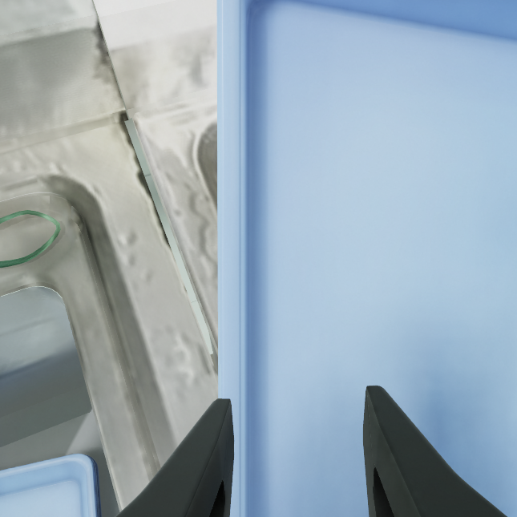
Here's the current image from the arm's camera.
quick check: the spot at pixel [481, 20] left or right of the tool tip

right

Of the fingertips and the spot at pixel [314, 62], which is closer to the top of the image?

The spot at pixel [314, 62].

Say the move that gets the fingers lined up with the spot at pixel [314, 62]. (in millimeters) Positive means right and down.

7, -45

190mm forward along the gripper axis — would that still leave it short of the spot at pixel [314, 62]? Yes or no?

No.

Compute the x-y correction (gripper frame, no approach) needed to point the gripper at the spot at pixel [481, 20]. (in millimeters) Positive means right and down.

79, -57

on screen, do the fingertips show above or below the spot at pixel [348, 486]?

Above.

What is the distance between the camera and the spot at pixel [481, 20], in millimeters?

234

